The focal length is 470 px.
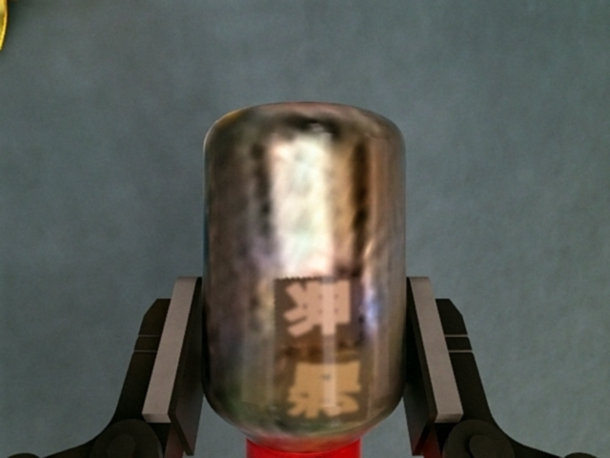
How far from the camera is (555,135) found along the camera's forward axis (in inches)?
13.97

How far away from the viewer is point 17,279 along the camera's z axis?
0.816ft

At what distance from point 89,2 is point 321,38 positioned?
0.125 metres

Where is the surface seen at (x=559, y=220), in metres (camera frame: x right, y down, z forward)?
(0.200, -0.006, 0.373)

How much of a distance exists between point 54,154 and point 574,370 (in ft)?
1.418

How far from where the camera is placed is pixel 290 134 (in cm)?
9.5

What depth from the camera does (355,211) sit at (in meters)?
0.097

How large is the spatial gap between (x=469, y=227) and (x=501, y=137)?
0.068m

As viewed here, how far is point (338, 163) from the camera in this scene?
0.313 feet

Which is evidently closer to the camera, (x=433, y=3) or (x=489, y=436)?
(x=489, y=436)

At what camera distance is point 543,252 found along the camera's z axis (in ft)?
1.226

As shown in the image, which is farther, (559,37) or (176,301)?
(559,37)

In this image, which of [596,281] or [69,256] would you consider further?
[596,281]

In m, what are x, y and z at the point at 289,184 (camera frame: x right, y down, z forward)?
(-0.003, -0.009, 0.095)

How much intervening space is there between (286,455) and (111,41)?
222mm

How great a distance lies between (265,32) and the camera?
268mm

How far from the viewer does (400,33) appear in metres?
0.297
